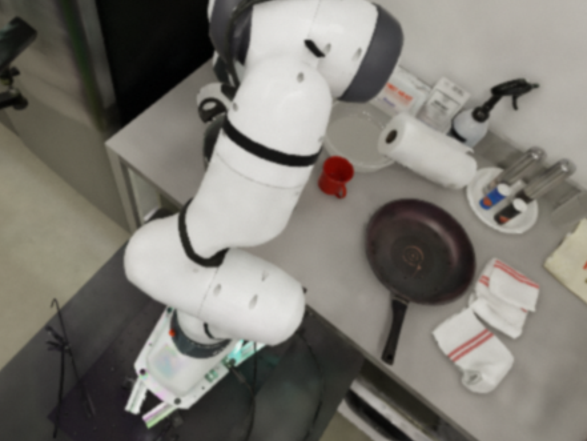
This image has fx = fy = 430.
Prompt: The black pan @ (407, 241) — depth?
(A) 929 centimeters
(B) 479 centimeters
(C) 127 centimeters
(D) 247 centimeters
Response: (C)

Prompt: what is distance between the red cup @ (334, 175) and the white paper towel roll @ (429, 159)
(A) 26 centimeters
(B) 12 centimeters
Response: (A)

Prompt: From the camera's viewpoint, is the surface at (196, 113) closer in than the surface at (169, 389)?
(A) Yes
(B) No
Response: (B)

